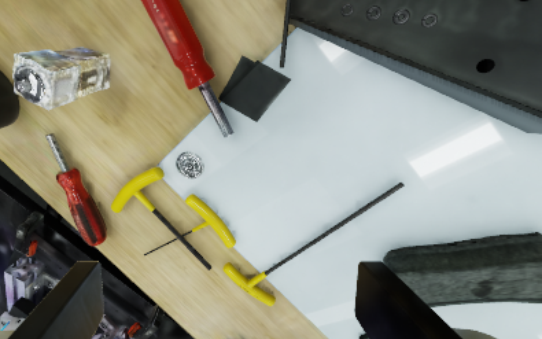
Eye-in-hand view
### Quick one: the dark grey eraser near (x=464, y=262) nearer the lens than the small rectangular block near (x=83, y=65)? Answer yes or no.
No

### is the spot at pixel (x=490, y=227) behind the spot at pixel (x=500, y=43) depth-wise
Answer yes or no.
Yes

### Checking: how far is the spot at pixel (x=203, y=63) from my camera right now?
Roughly 220 mm

